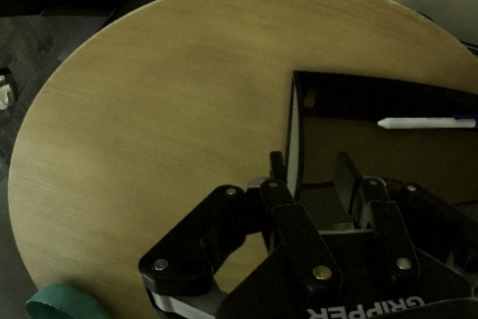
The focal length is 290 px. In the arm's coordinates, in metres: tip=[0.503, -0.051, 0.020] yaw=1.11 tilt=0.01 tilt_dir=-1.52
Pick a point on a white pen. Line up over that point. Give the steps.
White pen: pixel (465, 123)
Where the gripper would land: (302, 150)
Gap right in the picture ≈ 0.189 m
Gap up in the picture ≈ 0.007 m
Picture right, in the arm's axes = (cos(yaw), sin(yaw)) = (cos(1.11), sin(1.11)) = (0.445, 0.896)
Picture up, in the arm's axes = (-sin(yaw), cos(yaw)) = (-0.896, 0.445)
Move = gap right * picture right + gap up * picture up = 0.189 * (0.445, 0.896) + 0.007 * (-0.896, 0.445) = (0.078, 0.172) m
Target = tip + move = (0.503, -0.051) + (0.078, 0.172) = (0.581, 0.121) m
Length of the move = sqrt(0.078^2 + 0.172^2) = 0.189 m
Lined up to begin with (within 0.02 m)? 0.189 >= 0.02, so no
